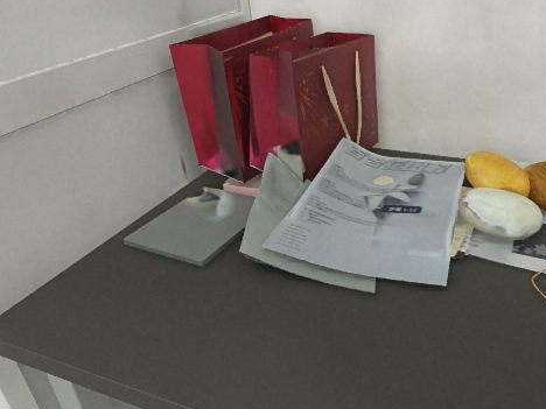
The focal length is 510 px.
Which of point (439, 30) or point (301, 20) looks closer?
point (439, 30)

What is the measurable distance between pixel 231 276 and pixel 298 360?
0.541ft

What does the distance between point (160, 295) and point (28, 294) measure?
0.163 metres

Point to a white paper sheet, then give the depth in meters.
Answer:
[541,249], 0.595 meters

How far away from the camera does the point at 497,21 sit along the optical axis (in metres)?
0.785

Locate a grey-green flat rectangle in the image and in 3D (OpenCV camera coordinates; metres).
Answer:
(207, 227), at (-0.088, 0.032, 0.717)

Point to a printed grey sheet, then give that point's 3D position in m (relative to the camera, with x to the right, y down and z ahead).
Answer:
[349,237], at (0.099, 0.042, 0.648)

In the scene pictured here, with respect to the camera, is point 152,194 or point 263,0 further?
point 263,0

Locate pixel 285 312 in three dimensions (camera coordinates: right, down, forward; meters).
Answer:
(0.014, 0.117, 0.552)

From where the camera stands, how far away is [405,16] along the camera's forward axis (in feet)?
2.802

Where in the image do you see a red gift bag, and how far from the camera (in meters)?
(317, 96), 0.748 meters

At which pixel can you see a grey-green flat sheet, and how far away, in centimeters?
(286, 192), 72.4 centimeters

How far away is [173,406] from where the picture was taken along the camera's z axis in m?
0.465

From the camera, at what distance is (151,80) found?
0.779 metres

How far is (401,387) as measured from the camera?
1.455 feet

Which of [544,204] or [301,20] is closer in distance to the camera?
[544,204]

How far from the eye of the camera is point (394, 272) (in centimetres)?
58.0

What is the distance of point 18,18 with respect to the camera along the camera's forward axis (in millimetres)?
603

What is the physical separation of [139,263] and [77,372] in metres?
0.175

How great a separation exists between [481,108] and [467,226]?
0.990ft

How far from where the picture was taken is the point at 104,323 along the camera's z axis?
1.880 ft

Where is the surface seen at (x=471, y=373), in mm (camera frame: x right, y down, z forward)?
(181, 154, 446)
